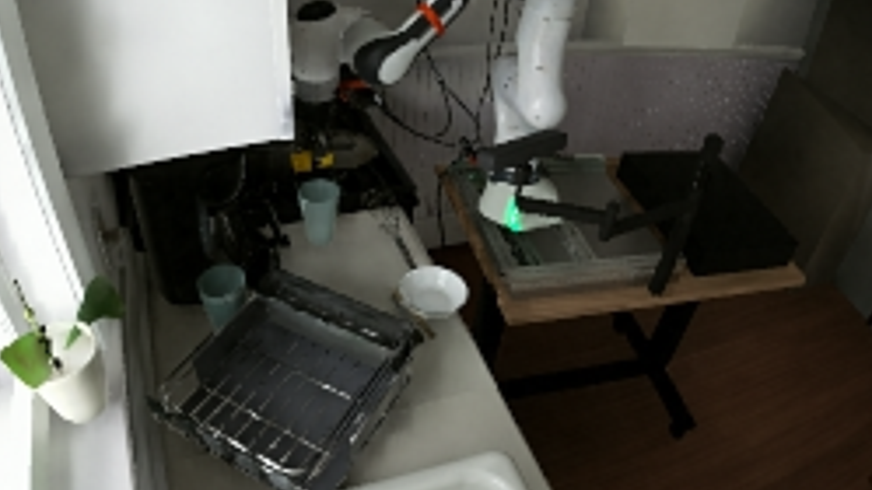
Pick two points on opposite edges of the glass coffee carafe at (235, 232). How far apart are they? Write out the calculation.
Physical size ≈ 14.2 cm
Opposite edges: (210, 243), (276, 215)
Size in the image = √((276 - 210)² + (243 - 215)²) = 72 px
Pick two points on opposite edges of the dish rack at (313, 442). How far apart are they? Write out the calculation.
Physical size ≈ 33.0 cm
Opposite edges: (210, 334), (374, 437)
Size in the image = √((374 - 210)² + (437 - 334)²) = 194 px
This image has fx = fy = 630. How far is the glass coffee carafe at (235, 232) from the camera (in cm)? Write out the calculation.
Distance = focal length · physical size / size in the image = 630 · 14.2 / 72 = 124.2 cm
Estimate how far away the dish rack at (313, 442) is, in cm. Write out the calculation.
Distance = focal length · physical size / size in the image = 630 · 33.0 / 194 = 107.2 cm
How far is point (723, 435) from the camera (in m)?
2.087
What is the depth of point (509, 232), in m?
1.511
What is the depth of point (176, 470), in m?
0.996
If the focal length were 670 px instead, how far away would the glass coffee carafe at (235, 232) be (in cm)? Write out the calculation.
Distance = focal length · physical size / size in the image = 670 · 14.2 / 72 = 132.1 cm
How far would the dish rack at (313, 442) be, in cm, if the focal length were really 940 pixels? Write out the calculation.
Distance = focal length · physical size / size in the image = 940 · 33.0 / 194 = 159.9 cm
